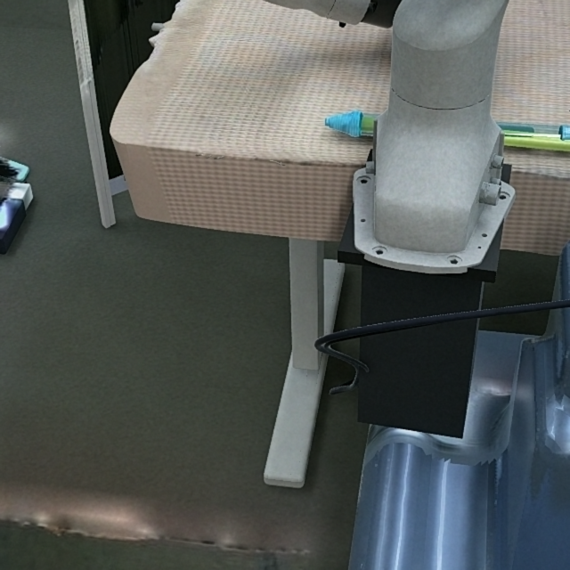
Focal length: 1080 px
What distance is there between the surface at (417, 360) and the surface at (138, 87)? From the surface at (417, 360) to the surface at (138, 87) it is 0.53 metres.
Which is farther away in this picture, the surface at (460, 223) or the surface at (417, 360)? Checking the surface at (460, 223) against the surface at (417, 360), the farther from the camera turns out to be the surface at (417, 360).
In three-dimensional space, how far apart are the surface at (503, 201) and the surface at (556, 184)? distance from the surface at (503, 201) to the surface at (556, 184) is roughly 0.12 metres
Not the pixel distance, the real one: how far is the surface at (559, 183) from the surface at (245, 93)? The distance of the surface at (559, 183) from the surface at (245, 93) is about 0.43 metres.
